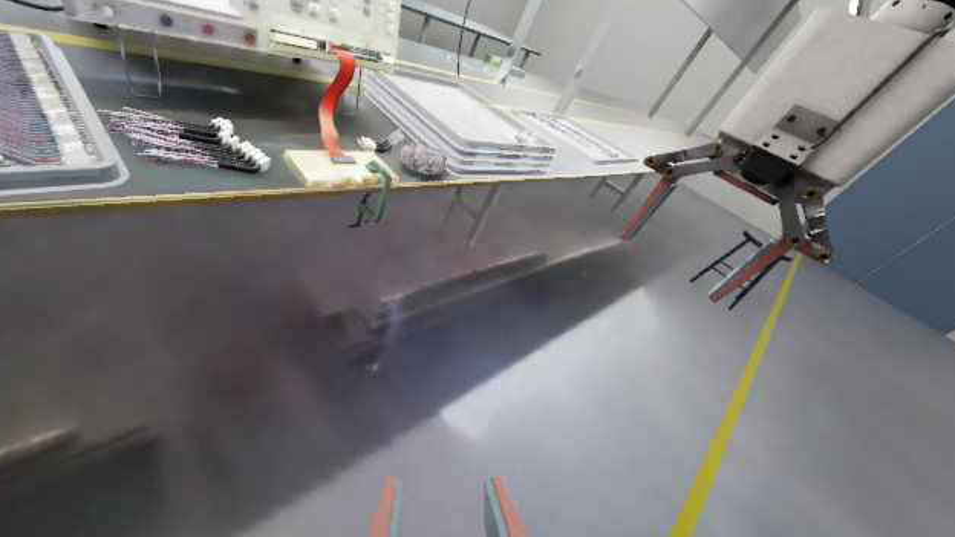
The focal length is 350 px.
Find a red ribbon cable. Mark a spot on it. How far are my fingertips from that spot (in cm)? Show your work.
Where the fingertips would meet: pixel (444, 503), depth ~ 14.7 cm
Red ribbon cable: pixel (343, 83), depth ~ 52.0 cm
Forward = object depth - fingertip depth = 52.0 - 14.7 = 37.3 cm
Right of the fingertips ~ -13.1 cm
Down from the fingertips ~ -37.3 cm
Distance = sqrt(forward**2 + right**2 + down**2) = sqrt(37.3**2 + (-13.1)**2 + (-37.3)**2) = 54.4 cm
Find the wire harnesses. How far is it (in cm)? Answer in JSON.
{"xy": [16, 87], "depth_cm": 38.1}
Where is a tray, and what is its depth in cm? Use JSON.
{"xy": [453, 107], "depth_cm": 77.4}
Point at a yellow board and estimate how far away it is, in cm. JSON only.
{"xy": [306, 170], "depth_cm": 44.8}
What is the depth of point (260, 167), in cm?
42.7
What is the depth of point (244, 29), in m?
0.46
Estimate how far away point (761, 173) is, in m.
0.23
